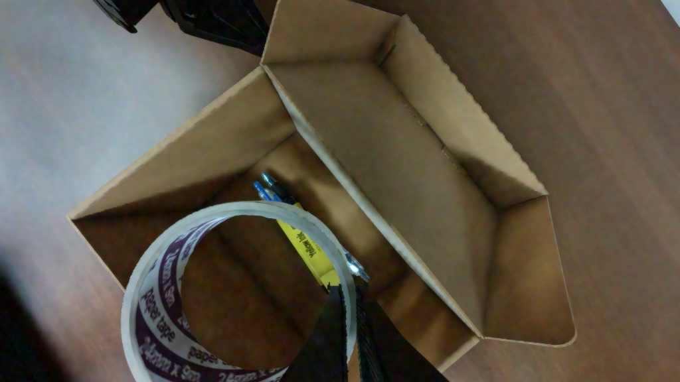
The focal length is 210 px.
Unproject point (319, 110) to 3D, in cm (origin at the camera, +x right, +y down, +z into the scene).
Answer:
(-1.2, -4.8, 12.1)

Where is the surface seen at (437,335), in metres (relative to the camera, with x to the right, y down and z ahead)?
(0.059, 0.088, 0.124)

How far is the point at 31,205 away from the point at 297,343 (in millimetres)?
302

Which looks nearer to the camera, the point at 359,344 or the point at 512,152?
the point at 359,344

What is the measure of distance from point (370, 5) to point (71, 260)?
40.2 cm

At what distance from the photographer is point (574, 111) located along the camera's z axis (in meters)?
0.214

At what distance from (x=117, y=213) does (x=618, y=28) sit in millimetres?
480

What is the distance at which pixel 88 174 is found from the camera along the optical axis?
209 millimetres

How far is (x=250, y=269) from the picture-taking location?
0.678ft

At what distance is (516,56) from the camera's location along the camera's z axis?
0.215 m

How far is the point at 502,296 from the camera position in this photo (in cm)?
12.4

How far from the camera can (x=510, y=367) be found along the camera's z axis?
0.684 feet

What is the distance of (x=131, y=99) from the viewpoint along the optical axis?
0.211m

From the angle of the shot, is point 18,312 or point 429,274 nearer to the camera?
point 429,274

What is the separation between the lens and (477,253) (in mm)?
145

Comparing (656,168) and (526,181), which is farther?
(656,168)

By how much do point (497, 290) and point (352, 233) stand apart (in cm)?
11.9

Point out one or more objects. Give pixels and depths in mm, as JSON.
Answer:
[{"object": "white tape roll", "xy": [151, 336], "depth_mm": 82}]
